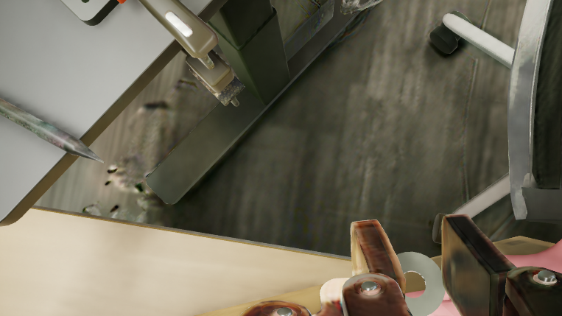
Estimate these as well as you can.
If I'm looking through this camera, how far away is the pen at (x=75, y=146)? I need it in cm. approximately 38.0cm
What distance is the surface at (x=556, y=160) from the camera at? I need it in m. approximately 0.689m
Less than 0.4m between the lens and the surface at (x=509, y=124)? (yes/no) no
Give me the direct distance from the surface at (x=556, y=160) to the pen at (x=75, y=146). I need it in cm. approximately 54.3cm
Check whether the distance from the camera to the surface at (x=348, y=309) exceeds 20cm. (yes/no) no
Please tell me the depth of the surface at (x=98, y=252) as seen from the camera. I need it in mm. approximately 542mm
